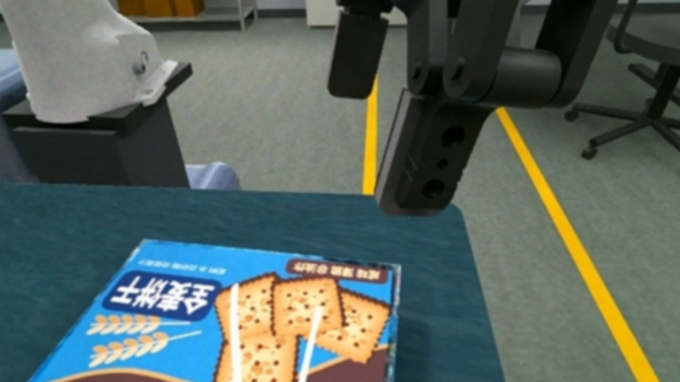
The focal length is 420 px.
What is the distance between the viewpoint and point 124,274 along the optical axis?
0.244 metres

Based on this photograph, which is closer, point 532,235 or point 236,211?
point 236,211

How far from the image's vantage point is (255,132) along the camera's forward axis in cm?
205.0

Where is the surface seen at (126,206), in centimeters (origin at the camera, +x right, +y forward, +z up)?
(-20.0, 38.2, -1.4)

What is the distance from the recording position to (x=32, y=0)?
17.27 inches

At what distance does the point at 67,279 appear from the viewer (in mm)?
308

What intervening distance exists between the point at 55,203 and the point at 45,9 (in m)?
0.225

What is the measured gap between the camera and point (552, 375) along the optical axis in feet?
3.319

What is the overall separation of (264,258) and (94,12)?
419 millimetres

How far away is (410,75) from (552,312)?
1.248 metres

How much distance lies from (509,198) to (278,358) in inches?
60.26

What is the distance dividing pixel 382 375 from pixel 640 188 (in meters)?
1.810

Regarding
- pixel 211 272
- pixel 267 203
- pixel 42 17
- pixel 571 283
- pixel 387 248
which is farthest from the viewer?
pixel 571 283

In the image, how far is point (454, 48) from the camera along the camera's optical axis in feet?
0.279

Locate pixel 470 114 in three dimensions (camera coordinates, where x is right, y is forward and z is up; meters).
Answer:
(0.032, 0.104, 0.019)

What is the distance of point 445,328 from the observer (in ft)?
0.892

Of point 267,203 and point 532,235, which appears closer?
point 267,203

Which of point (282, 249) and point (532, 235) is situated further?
point (532, 235)

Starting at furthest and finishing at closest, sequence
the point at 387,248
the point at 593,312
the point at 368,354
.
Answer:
the point at 593,312 > the point at 387,248 > the point at 368,354

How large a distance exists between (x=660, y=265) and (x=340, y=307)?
145.0 centimetres

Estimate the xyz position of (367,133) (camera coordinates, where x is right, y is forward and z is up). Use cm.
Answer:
(13.0, 201.6, 27.4)

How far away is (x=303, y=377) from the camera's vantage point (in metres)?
0.191

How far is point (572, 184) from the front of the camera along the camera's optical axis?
5.404ft
